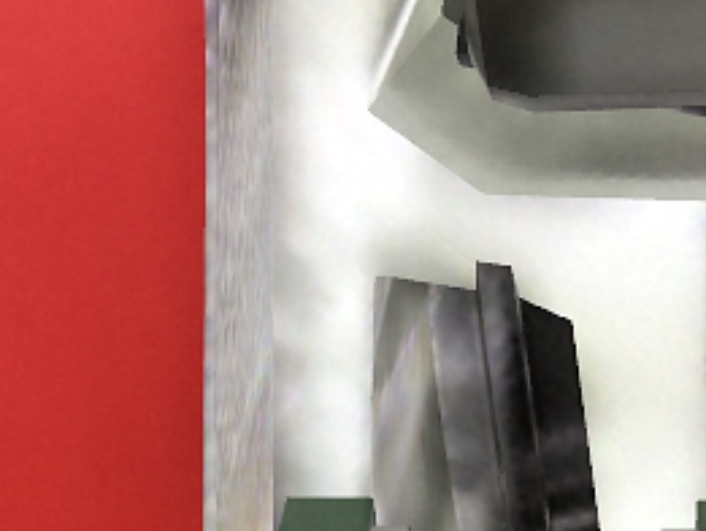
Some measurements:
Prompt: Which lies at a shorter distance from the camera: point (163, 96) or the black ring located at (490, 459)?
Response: the black ring located at (490, 459)

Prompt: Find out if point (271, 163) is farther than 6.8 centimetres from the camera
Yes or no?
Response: yes

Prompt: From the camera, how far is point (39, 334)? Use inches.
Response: 7.7 inches

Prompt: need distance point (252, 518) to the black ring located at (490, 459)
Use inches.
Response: 0.7 inches

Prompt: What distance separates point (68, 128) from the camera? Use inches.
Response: 7.4 inches

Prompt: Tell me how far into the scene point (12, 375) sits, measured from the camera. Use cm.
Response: 19.7 centimetres

